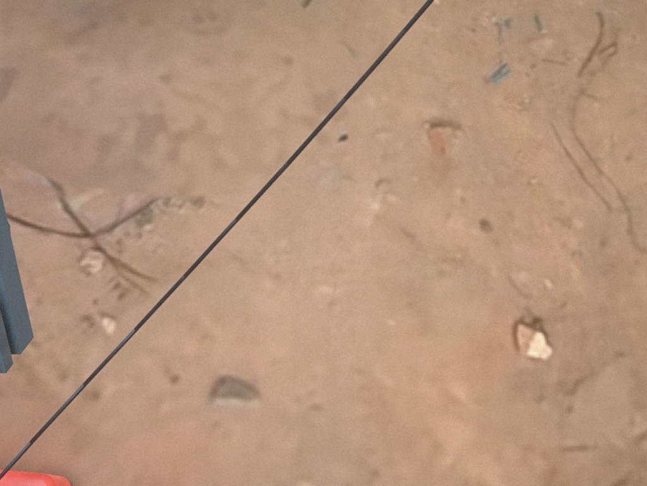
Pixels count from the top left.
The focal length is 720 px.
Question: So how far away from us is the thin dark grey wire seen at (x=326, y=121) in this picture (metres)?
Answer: 0.293

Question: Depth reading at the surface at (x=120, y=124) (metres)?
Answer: 0.445

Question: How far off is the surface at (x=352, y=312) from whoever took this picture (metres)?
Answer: 0.412

